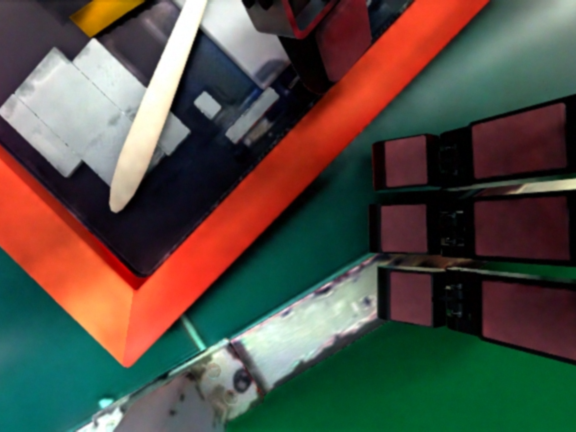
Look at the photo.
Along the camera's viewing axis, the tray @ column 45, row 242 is 14 centimetres out.
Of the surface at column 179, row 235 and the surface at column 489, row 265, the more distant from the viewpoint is the surface at column 489, row 265.
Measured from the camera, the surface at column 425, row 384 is 18 centimetres away.
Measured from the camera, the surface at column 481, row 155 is 13 centimetres away.
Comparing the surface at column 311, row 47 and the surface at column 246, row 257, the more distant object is the surface at column 246, row 257.
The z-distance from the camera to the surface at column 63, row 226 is 14 centimetres.
